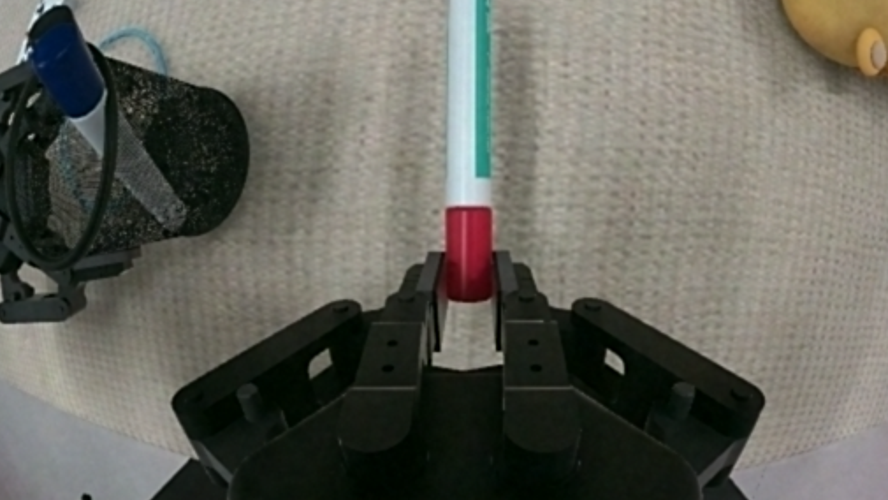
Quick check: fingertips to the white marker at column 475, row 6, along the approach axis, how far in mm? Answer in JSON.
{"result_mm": 21}
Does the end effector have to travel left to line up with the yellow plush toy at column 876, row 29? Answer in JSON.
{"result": false}
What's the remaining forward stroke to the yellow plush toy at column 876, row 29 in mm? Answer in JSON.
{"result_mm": 24}
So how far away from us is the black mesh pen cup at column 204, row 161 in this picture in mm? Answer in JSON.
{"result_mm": 150}
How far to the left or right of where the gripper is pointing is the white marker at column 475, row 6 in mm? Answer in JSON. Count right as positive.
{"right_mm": 3}
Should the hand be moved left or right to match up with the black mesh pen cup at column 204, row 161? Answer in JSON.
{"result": "left"}
